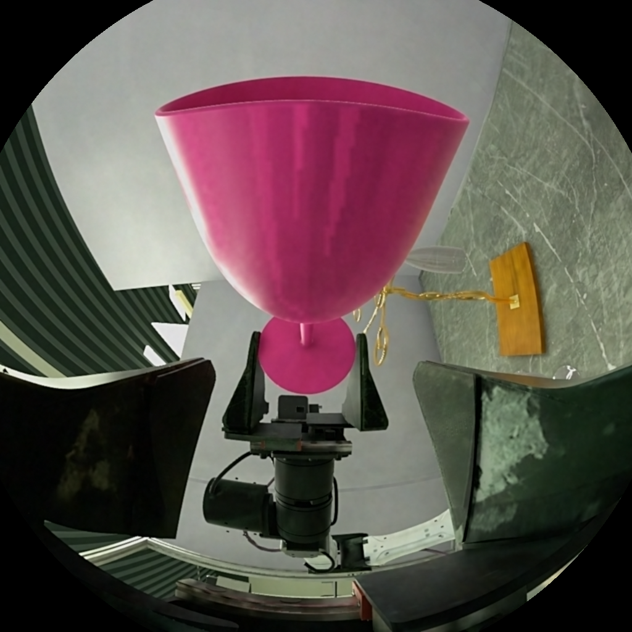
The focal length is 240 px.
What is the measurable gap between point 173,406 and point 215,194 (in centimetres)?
6.5

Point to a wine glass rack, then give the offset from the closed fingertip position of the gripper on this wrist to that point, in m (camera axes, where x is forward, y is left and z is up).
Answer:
(523, 321), offset (0.251, -0.392, 0.003)

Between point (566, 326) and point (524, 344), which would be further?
point (524, 344)

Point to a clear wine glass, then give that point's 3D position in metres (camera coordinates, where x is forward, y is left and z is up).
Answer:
[440,255], at (0.405, -0.231, 0.113)

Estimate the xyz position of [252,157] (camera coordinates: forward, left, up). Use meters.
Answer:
(0.031, 0.010, 0.024)

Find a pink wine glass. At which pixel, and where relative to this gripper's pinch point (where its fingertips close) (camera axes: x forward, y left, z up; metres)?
(315,247), offset (-0.046, 0.000, 0.028)

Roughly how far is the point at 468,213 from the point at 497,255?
0.165m

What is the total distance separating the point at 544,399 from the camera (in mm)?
34

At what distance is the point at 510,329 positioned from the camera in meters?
0.384

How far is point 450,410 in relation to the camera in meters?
0.070

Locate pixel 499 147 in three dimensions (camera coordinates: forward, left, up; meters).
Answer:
(0.344, -0.410, 0.375)

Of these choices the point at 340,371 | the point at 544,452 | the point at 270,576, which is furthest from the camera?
the point at 270,576

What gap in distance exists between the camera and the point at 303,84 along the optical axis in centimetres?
6.8

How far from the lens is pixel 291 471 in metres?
0.182

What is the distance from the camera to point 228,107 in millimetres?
24

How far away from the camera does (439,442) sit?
0.243 feet

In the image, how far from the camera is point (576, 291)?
0.750 ft

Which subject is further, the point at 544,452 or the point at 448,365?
the point at 448,365

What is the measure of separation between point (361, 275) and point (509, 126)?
605 millimetres

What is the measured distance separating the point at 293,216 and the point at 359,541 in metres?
0.543
